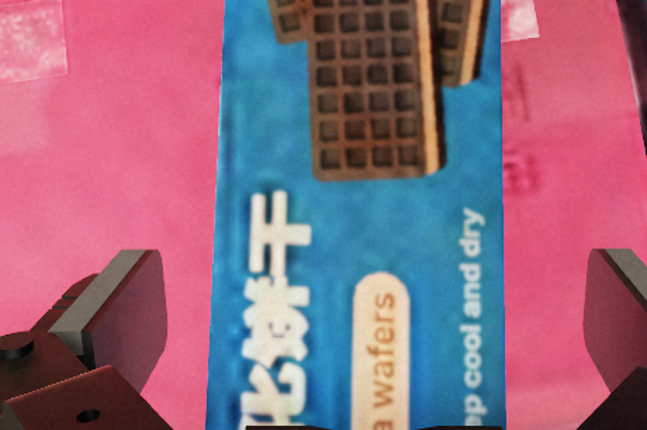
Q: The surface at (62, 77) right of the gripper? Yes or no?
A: No
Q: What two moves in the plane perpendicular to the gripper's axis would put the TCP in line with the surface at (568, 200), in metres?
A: Move 0.069 metres to the right and 0.016 metres down.
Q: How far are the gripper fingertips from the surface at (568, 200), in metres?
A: Roughly 0.129 metres.
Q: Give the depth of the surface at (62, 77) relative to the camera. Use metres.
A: 0.269 metres, roughly.
